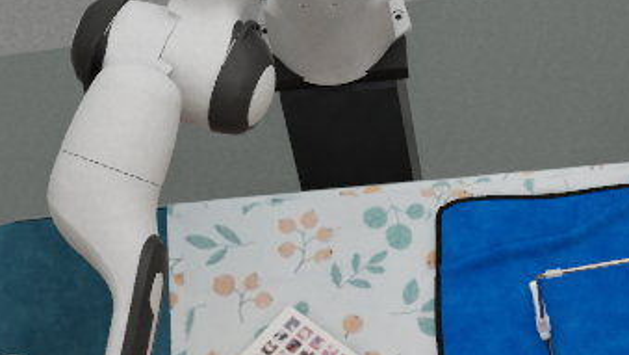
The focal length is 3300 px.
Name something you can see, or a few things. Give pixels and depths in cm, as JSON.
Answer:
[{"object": "wire rack", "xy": [542, 328], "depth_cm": 369.4}, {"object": "blue towel", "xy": [483, 324], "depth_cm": 372.6}]

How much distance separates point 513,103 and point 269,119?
13.84 inches

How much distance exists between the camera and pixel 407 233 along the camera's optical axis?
380.6 centimetres

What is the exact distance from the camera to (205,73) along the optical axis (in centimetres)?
339.3

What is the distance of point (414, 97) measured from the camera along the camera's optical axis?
15.600 ft

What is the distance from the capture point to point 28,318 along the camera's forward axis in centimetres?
381.0

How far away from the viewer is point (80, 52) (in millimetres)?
3425

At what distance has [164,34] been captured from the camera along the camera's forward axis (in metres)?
3.41

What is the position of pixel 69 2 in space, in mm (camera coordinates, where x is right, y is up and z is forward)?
(-364, 259, 4911)

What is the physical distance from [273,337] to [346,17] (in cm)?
38.4

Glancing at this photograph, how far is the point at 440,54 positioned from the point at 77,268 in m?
1.09

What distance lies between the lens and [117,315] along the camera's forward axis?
3314 millimetres

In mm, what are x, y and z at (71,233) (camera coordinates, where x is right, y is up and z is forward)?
(-245, -56, 3330)

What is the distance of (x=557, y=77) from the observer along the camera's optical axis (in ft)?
15.57

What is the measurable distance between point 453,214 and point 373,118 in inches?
8.66
